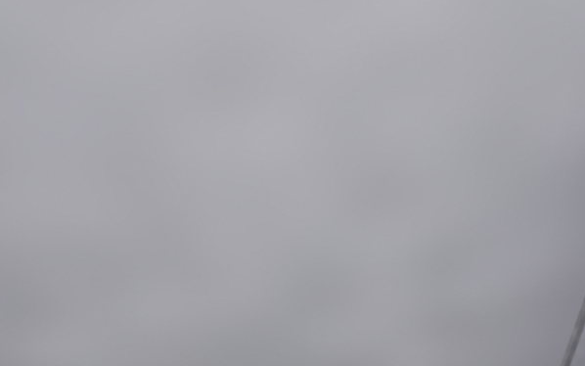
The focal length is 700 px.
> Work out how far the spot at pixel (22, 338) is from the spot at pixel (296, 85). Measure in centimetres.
58.5
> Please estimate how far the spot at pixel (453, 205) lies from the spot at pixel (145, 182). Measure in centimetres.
45.5
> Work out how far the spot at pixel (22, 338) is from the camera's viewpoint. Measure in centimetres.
109.5
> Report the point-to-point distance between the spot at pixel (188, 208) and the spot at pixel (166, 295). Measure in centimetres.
16.1
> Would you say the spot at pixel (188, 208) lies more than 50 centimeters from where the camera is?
yes
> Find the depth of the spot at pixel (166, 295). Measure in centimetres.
108.4
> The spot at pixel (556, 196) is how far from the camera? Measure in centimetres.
107.4
